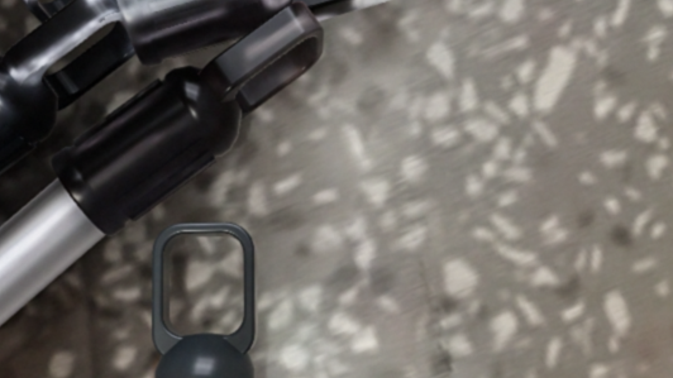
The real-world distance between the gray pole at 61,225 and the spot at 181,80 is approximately 2.0 in.
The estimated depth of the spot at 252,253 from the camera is 7.0 in.
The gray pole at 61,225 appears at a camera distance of 6.9 in.
